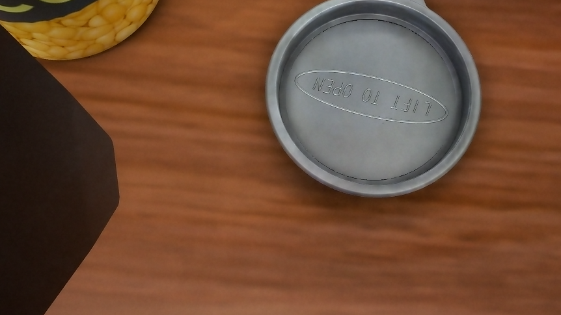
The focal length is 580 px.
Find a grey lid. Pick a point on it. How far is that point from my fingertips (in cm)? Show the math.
Where the fingertips would meet: pixel (342, 168), depth ≈ 9.5 cm
Grey lid: pixel (409, 122), depth ≈ 18.2 cm
Ahead = object depth - fingertip depth = 18.2 - 9.5 = 8.7 cm
Right of the fingertips ≈ 2.7 cm
Down from the fingertips ≈ -0.6 cm
Distance = sqrt(ahead^2 + right^2 + down^2) = sqrt(8.7^2 + 2.7^2 + (-0.6)^2) = 9.1 cm
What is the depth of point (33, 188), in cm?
6.7
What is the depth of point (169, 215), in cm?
17.4
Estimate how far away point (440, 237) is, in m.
0.17
